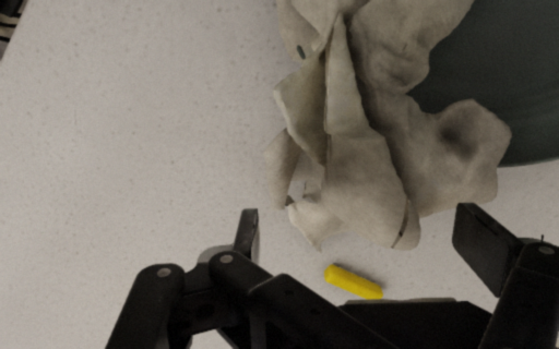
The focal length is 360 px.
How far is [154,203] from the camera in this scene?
10.33 inches

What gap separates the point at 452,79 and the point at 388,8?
85 millimetres

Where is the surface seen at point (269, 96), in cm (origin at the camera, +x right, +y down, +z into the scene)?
(-0.6, -4.7, 22.0)

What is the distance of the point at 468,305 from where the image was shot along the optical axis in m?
0.094

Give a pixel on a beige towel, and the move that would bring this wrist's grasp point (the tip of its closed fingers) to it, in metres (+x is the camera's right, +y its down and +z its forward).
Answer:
[351,117], offset (-0.004, -0.041, -0.021)

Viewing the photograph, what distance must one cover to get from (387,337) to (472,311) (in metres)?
0.025

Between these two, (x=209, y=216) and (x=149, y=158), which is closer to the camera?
(x=149, y=158)

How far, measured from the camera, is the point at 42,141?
237 mm

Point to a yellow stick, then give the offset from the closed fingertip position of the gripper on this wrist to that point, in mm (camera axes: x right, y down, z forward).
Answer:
[340, 276], offset (14, 62, 113)

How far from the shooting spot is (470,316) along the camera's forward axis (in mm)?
90

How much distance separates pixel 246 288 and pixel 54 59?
0.191 m

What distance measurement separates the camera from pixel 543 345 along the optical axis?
73 mm

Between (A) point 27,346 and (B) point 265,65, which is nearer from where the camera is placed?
(B) point 265,65

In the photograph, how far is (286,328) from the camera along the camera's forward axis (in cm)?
8.4

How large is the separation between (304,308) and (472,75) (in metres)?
0.183

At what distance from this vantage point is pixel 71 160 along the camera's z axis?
0.802 ft

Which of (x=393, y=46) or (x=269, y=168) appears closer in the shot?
(x=393, y=46)

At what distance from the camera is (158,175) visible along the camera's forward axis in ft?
0.819

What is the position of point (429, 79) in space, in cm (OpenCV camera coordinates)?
(8.6, -5.5, 20.8)
